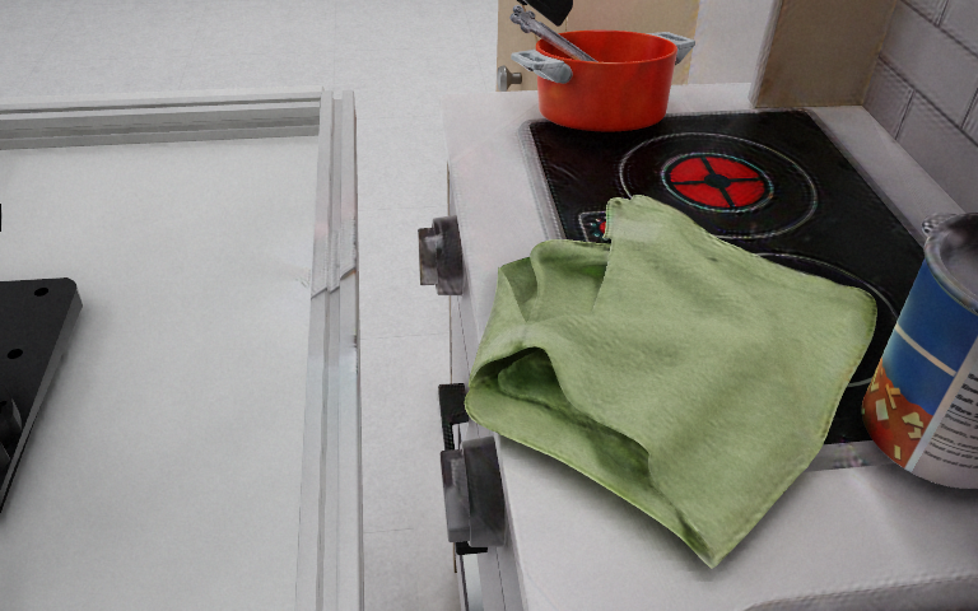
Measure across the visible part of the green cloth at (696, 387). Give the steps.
Actual size ~ 14.7 cm
Opposite edges: (495, 294), (822, 445)
Size in pixels = sqrt((822 - 495)**2 + (445 - 294)**2) = 360 px
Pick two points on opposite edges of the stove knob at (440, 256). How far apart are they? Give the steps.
Actual size ~ 4.6 cm
Opposite edges: (438, 217), (442, 295)
Size in pixels = sqrt((442 - 438)**2 + (295 - 217)**2) = 78 px
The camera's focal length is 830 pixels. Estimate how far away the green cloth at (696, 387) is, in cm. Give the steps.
Distance = focal length * actual size / size in pixels = 830 * 14.7 / 360 = 33.9 cm
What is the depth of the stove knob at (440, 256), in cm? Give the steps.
Distance = focal length * actual size / size in pixels = 830 * 4.6 / 78 = 48.9 cm
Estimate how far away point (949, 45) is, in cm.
46.1
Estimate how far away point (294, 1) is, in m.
2.005
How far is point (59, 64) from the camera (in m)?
1.728
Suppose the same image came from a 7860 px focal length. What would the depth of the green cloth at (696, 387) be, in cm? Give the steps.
Distance = focal length * actual size / size in pixels = 7860 * 14.7 / 360 = 320.9 cm
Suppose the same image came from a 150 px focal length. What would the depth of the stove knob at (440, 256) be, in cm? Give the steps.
Distance = focal length * actual size / size in pixels = 150 * 4.6 / 78 = 8.8 cm
